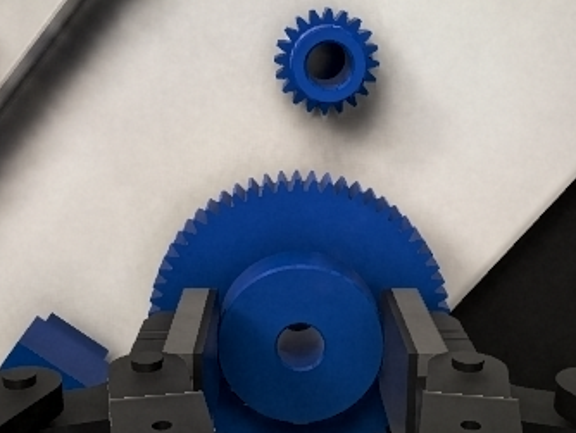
- How far away does the large blue gear near [313, 397] sit from the point where this was shot?
a: 4 inches
b: 7 inches
- b
- How far away does pixel [181, 411] sit from the point where this was shot?
a: 18 inches
b: 9 inches
c: 4 inches
d: 2 inches
- c
- How far away does pixel [319, 426] sit from the point where this was shot?
a: 4 inches
b: 8 inches
- b
- How far away does pixel [432, 428] sit from the point where this was shot?
a: 8 inches
b: 4 inches
- b
- How far away does pixel [195, 266] sit from the point where this was shot?
a: 7 inches
b: 4 inches
- a
